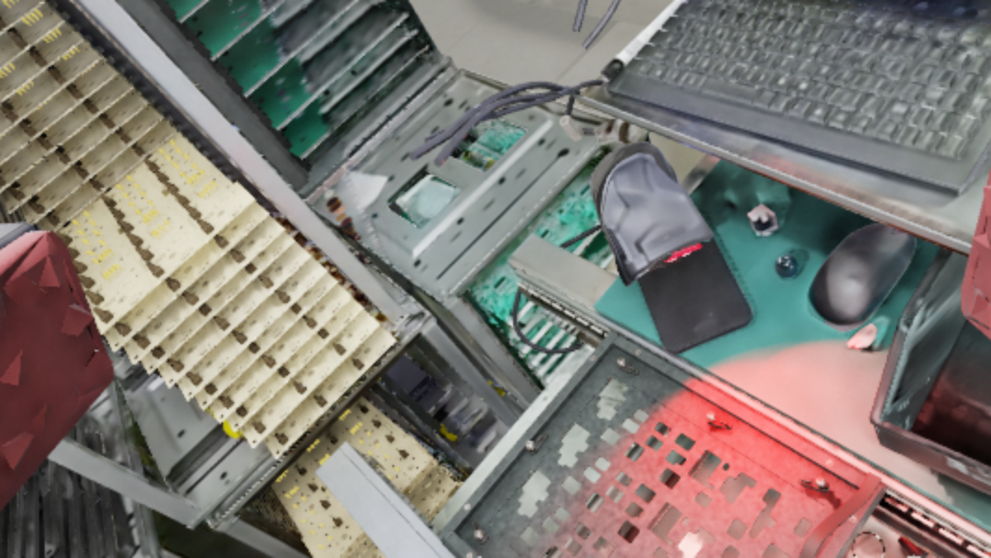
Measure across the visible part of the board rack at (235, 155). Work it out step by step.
Physical size: about 3.7 cm
Edge pixels: (161, 116), (194, 85)
Apparent size = sqrt((194 - 161)^2 + (116 - 85)^2) = 45 px
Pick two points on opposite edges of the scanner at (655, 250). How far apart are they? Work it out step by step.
Physical size: about 7.1 cm
Edge pixels: (617, 270), (706, 224)
Apparent size = sqrt((706 - 617)^2 + (270 - 224)^2) = 100 px
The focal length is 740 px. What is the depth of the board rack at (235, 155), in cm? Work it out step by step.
Distance from the camera = focal length * physical size / apparent size = 740 * 3.7 / 45 = 60.8 cm
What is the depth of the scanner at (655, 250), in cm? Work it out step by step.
Distance from the camera = focal length * physical size / apparent size = 740 * 7.1 / 100 = 52.5 cm
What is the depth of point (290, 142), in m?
1.060
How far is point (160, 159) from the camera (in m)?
0.750
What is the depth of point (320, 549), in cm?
84.9
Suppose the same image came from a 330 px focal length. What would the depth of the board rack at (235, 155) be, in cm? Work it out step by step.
Distance from the camera = focal length * physical size / apparent size = 330 * 3.7 / 45 = 27.1 cm
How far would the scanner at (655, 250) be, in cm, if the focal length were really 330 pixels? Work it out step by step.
Distance from the camera = focal length * physical size / apparent size = 330 * 7.1 / 100 = 23.4 cm
